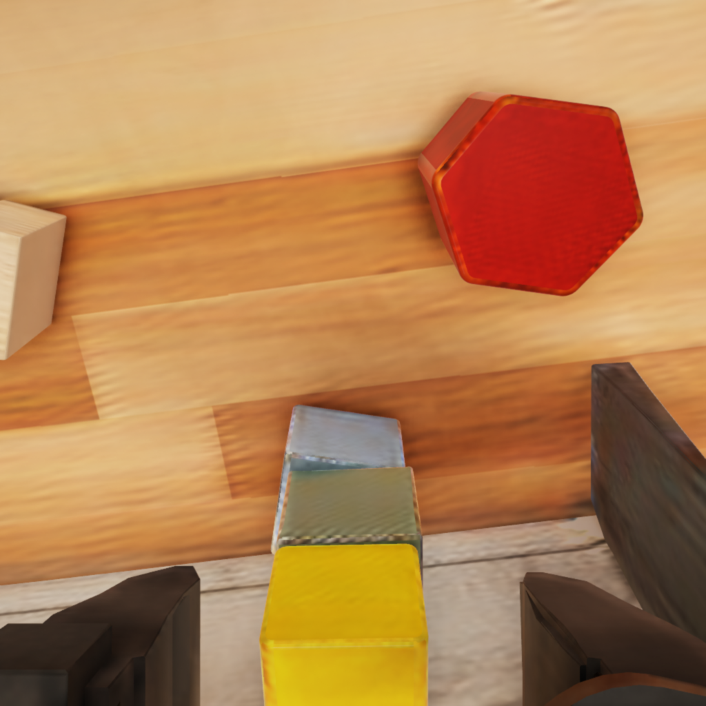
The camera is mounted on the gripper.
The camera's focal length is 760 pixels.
Input: Does the red hexagonal block near (524, 170) measure less than 0.02m from side to side? True or false?
Output: false
Input: Report the depth value at the red hexagonal block near (524, 170). [m] A rough figure will do.
Output: From the lens, the red hexagonal block near (524, 170) is about 0.15m away.
